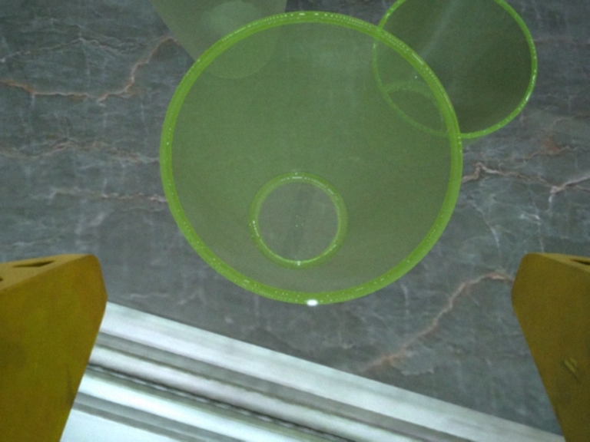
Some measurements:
up/down move to align with the green clear cup @ (299, 118) (tool frame) = Up by 0.7cm.
up/down move to align with the spot at (204, 374) (tool frame) = Down by 15.6cm.
up/down move to align with the spot at (211, 292) (tool frame) = Down by 9.9cm.
the green clear cup @ (299, 118) ahead of fingertips along the approach axis = 10.7cm.
lateral correction for the spot at (485, 154) = Right.
L/R of the spot at (211, 292) w.r.t. gripper = Left.
the spot at (485, 154) distance to camera = 26.4cm.
